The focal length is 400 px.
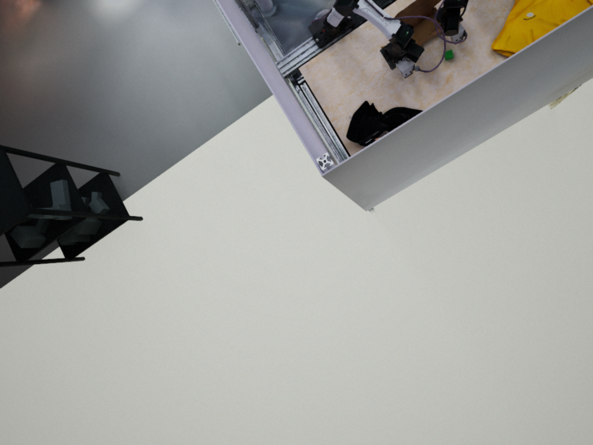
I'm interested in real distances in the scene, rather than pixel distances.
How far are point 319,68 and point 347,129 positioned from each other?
1.088 feet

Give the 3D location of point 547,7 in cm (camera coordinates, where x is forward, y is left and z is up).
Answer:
(162.8, -102.9, 87.9)

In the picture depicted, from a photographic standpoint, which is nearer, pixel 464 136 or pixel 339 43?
pixel 464 136

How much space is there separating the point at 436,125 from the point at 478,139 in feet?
2.884

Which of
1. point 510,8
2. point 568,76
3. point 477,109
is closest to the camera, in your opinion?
point 477,109

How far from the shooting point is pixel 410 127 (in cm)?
90.6

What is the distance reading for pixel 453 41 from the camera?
166.8cm

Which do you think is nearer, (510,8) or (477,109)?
(477,109)

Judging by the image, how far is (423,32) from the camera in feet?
5.888

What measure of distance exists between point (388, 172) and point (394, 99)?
0.641 meters

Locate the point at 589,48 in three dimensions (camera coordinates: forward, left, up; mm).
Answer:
(1159, -854, 506)

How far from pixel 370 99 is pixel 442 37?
0.389m

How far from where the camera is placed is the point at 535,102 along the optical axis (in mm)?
1619

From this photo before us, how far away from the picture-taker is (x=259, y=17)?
6.584ft

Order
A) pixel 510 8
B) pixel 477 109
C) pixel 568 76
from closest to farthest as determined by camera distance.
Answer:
1. pixel 477 109
2. pixel 568 76
3. pixel 510 8

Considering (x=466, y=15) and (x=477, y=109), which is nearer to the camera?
(x=477, y=109)

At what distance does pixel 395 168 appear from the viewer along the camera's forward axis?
4.386 feet

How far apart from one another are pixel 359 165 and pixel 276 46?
1.251m

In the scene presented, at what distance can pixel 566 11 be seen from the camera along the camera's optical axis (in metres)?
1.592

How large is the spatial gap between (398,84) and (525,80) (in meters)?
0.777

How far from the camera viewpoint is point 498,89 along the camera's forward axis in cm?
102.2

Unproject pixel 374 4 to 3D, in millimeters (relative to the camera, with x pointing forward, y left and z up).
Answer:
(1450, -284, 796)

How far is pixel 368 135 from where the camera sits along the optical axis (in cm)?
177.8
